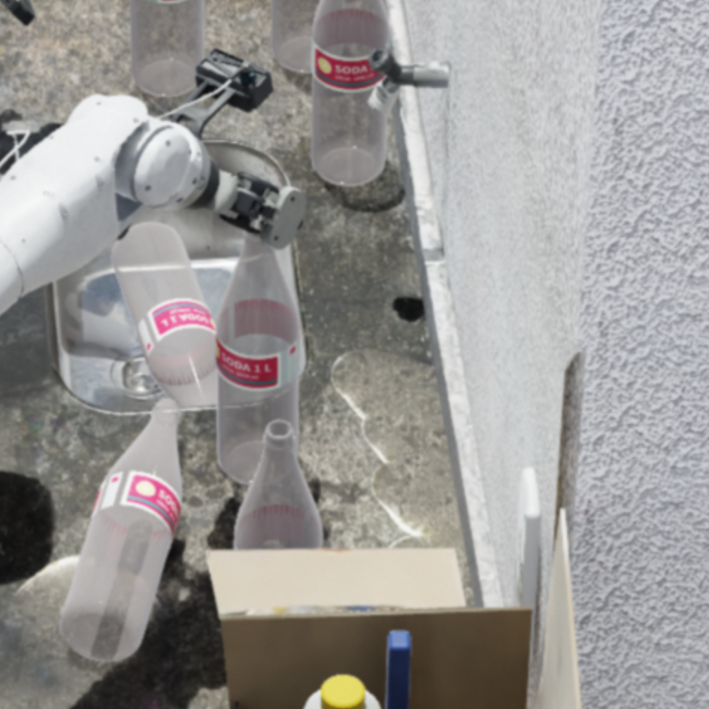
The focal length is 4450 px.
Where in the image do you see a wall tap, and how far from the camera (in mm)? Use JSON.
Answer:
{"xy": [432, 76], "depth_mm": 4520}

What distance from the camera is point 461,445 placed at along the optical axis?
4435 millimetres

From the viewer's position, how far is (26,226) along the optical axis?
3893 millimetres

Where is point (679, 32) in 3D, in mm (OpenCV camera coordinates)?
(256, -253, 3498)

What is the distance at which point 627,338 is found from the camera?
146.35 inches

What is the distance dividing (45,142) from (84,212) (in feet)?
0.260

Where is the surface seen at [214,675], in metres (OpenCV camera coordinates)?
(-0.135, 0.308, 4.284)

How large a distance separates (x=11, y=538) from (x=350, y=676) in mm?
697

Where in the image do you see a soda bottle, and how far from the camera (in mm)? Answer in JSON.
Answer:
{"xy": [154, 482], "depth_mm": 4365}

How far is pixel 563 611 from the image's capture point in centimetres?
378.3

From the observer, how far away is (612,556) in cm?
389.4

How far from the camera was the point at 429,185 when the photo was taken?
472.2cm

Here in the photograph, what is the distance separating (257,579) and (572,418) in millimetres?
333

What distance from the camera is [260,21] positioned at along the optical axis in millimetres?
5021

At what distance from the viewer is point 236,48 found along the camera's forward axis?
4.985 metres
